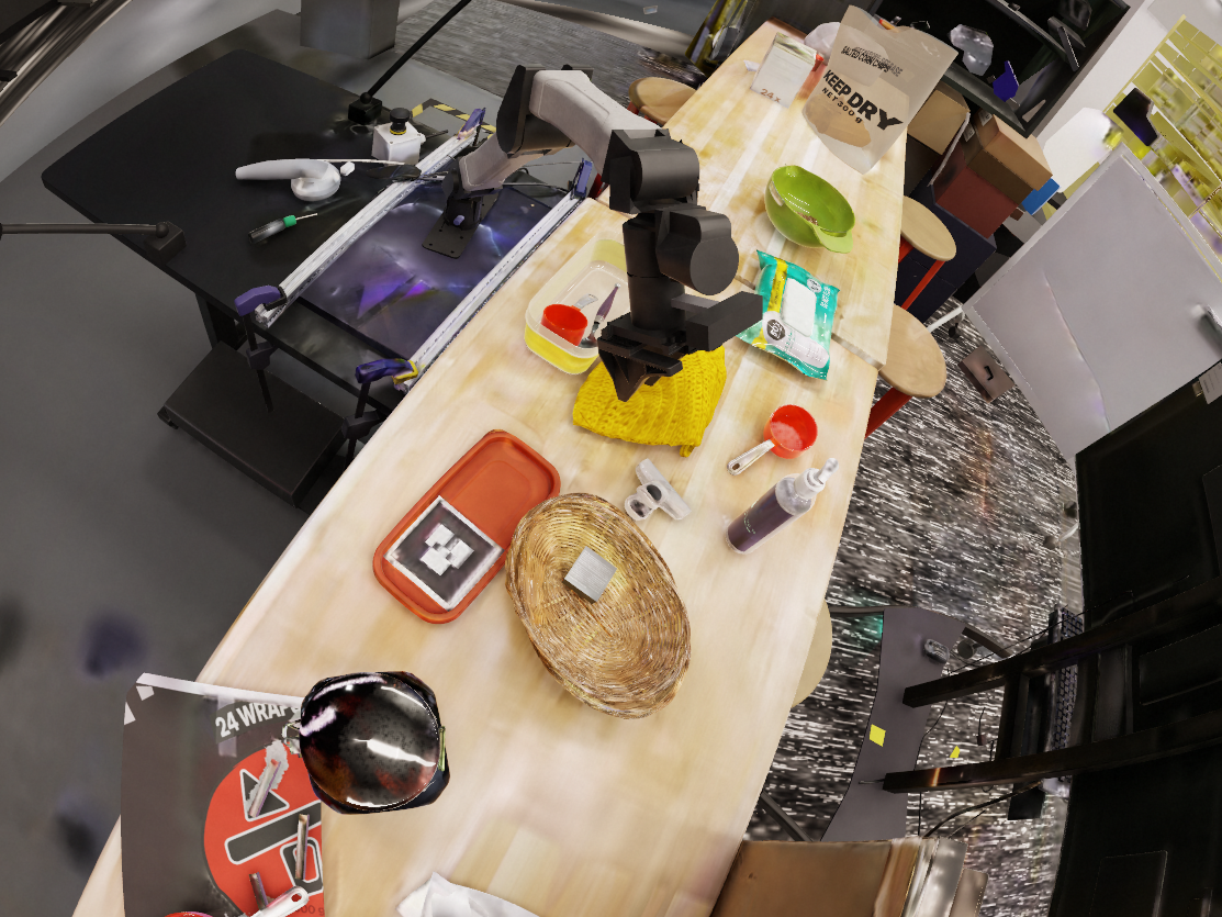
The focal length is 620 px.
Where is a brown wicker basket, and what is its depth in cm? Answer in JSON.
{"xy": [620, 660], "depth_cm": 64.2}
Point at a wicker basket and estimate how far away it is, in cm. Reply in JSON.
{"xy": [530, 539], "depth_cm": 63.2}
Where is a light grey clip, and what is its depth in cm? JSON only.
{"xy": [663, 496], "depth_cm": 74.1}
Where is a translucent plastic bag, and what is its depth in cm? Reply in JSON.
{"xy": [861, 132], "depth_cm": 133.7}
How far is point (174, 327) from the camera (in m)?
1.625
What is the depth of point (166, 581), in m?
1.300
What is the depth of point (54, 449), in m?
1.302
